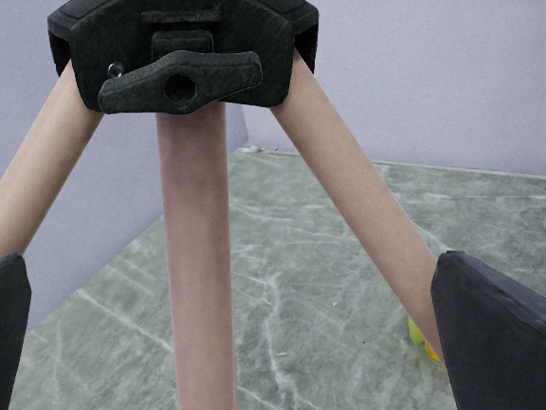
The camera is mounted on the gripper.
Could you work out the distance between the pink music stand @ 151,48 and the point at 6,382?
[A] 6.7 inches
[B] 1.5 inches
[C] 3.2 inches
[C]
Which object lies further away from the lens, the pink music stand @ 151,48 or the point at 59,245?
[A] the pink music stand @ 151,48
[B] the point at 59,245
[B]
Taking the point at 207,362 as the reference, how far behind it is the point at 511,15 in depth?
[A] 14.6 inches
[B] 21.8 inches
[B]
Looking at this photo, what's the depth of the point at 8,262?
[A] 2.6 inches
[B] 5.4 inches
[B]
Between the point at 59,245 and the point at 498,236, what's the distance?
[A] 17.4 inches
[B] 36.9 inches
[A]
